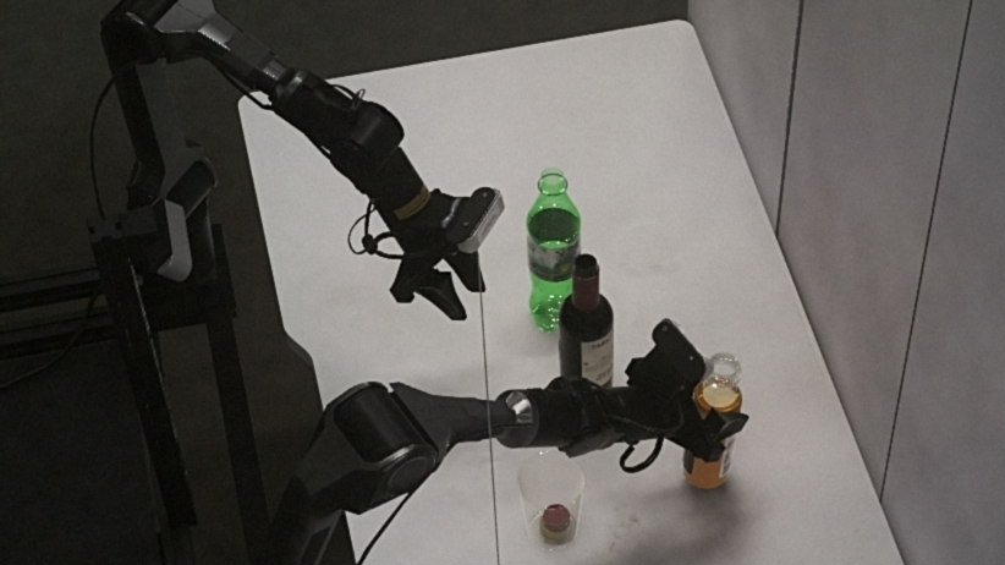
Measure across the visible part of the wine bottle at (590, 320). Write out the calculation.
Real size: about 6.1 cm
Edges: (557, 320), (613, 320)
Apparent size = 613 - 557 = 56 px
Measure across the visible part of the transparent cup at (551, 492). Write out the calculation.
Real size: about 11.2 cm
Edges: (551, 451), (551, 550)
Apparent size = 550 - 451 = 99 px
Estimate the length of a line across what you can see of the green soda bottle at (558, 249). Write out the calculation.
Real size: about 6.2 cm
Edges: (527, 250), (581, 249)
Apparent size = sqrt((581 - 527)^2 + (250 - 249)^2) = 54 px
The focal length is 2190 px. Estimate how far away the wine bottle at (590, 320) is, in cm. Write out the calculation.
Depth = focal length * real size / apparent size = 2190 * 6.1 / 56 = 238.6 cm
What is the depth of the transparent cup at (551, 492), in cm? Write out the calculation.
Depth = focal length * real size / apparent size = 2190 * 11.2 / 99 = 247.8 cm
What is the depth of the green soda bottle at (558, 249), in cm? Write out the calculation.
Depth = focal length * real size / apparent size = 2190 * 6.2 / 54 = 251.4 cm
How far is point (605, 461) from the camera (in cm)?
244.9
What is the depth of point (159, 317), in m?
2.53
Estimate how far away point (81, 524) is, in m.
2.40
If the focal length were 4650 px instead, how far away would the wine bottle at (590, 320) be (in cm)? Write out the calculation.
Depth = focal length * real size / apparent size = 4650 * 6.1 / 56 = 506.5 cm
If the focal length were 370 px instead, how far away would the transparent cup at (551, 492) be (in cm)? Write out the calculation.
Depth = focal length * real size / apparent size = 370 * 11.2 / 99 = 41.9 cm
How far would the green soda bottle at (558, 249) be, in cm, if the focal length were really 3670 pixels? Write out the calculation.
Depth = focal length * real size / apparent size = 3670 * 6.2 / 54 = 421.4 cm
